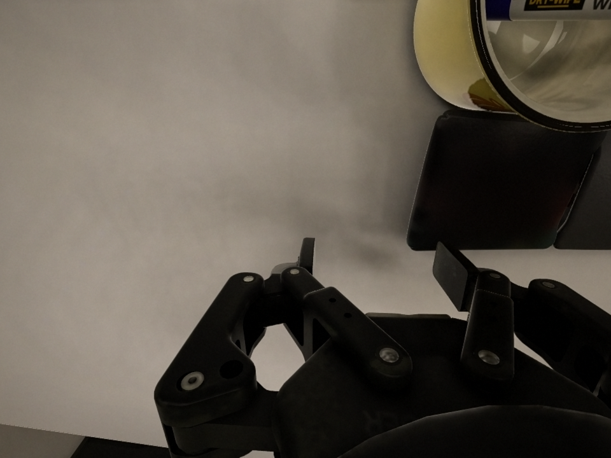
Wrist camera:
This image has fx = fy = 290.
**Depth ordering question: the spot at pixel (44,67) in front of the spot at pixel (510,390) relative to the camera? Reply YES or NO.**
NO

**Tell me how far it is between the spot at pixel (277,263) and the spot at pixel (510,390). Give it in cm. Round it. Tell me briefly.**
It comes to 18 cm.

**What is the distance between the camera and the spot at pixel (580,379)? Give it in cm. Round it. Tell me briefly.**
Depth: 9 cm.

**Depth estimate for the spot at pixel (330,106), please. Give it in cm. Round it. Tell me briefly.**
It's 18 cm away.

